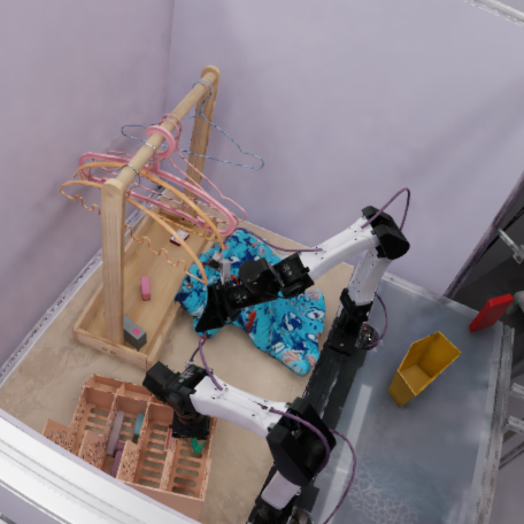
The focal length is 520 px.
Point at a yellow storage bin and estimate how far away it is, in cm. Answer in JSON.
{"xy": [438, 347], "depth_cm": 139.8}
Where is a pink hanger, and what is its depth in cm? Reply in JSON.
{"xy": [184, 184], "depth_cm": 111.8}
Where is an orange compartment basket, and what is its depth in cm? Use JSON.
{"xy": [105, 400], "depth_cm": 120.2}
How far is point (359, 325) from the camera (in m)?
1.455
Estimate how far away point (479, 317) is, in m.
1.531
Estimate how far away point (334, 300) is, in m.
1.584
